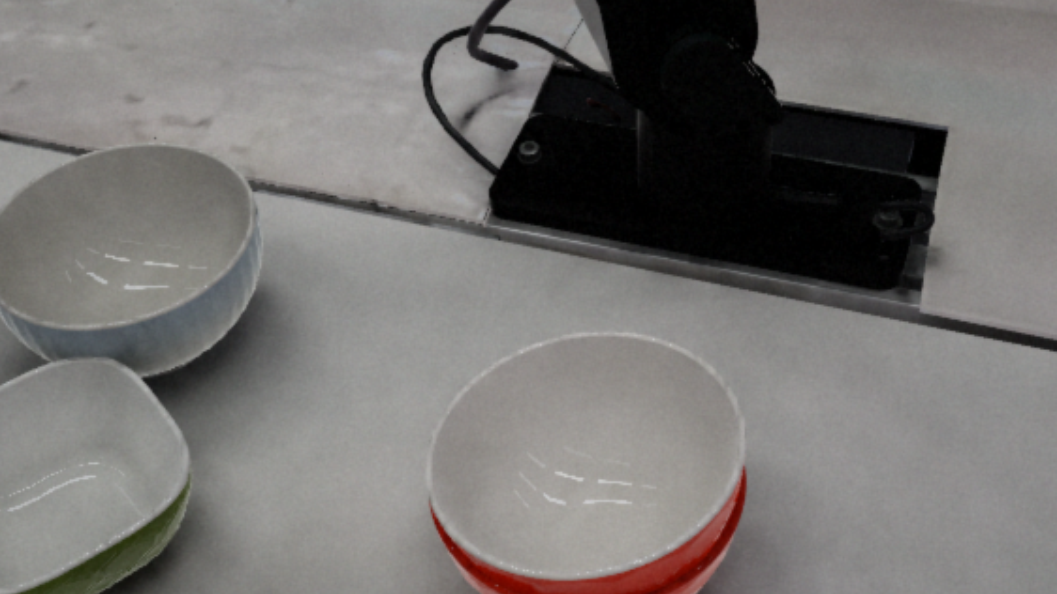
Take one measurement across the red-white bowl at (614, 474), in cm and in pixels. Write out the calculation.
Real size ≈ 11.2 cm
Edges: (425, 467), (742, 467)
Apparent size = 742 − 425 = 317 px
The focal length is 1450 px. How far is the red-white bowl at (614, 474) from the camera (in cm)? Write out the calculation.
Depth = focal length × real size / apparent size = 1450 × 11.2 / 317 = 51.2 cm
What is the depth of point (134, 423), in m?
0.59
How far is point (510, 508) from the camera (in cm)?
54.3
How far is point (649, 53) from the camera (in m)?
0.59
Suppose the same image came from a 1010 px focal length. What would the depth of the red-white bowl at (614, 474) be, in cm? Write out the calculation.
Depth = focal length × real size / apparent size = 1010 × 11.2 / 317 = 35.7 cm
